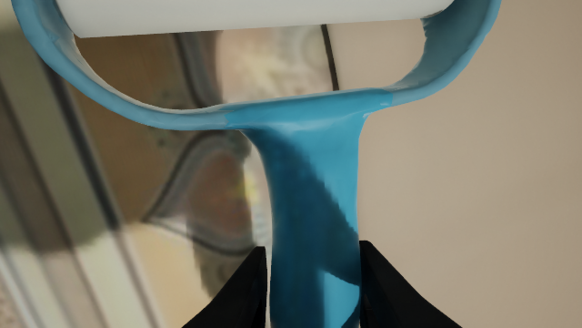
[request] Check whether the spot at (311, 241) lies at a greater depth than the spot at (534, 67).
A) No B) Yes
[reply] A)
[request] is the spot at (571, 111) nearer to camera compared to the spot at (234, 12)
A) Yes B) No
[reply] B)
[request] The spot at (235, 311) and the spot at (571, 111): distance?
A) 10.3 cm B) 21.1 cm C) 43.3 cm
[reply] B)
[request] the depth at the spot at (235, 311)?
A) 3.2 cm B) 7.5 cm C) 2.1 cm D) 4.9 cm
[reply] B)
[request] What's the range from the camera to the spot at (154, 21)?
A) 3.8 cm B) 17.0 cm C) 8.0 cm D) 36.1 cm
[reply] C)
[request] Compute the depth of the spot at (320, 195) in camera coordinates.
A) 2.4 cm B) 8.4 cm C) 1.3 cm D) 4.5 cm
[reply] B)
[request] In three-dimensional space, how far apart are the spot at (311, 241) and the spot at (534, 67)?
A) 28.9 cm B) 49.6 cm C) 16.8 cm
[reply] C)
